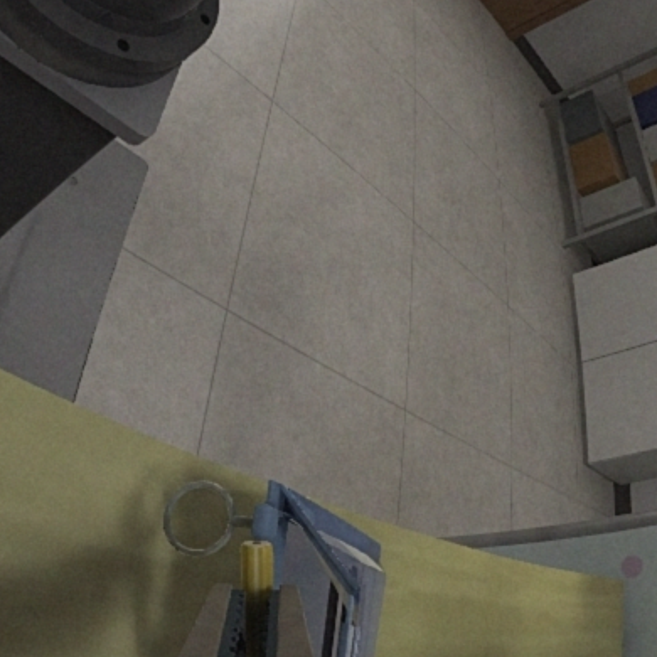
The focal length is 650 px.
[request] From where this photo was taken, how far away is the blue pen pouch? In centimeters, please.
[reply] 19.6
[request] How far to the side of the end effector does the blue pen pouch lie? In centimeters, please. Count right as positive.
[reply] 1.6
